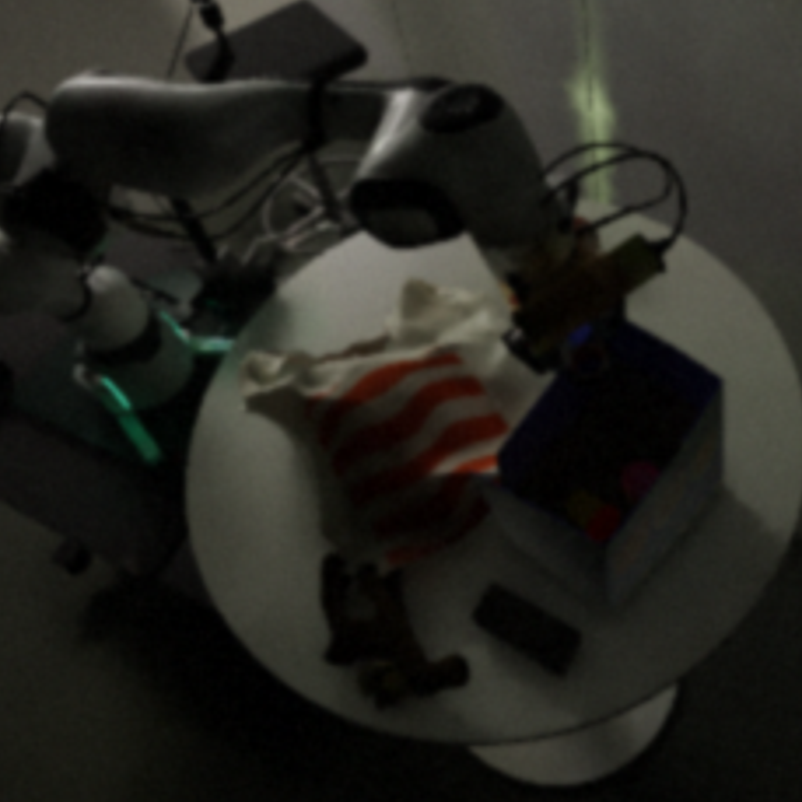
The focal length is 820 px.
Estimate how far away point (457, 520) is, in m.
1.069
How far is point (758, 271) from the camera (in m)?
1.639
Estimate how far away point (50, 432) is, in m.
1.443
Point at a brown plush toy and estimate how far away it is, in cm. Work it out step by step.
Pixel: (401, 663)
Endpoints: (323, 557), (421, 696)
Apparent span = sqrt((421 - 323)^2 + (696 - 557)^2) = 170 px
Physical span ≈ 20.9 cm
Depth = focal length * physical span / apparent span = 820 * 20.9 / 170 = 100.8 cm
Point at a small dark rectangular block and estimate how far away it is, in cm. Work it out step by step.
Pixel: (558, 639)
Endpoints: (479, 600), (573, 656)
Apparent span = sqrt((573 - 479)^2 + (656 - 600)^2) = 109 px
Physical span ≈ 12.7 cm
Depth = focal length * physical span / apparent span = 820 * 12.7 / 109 = 95.5 cm
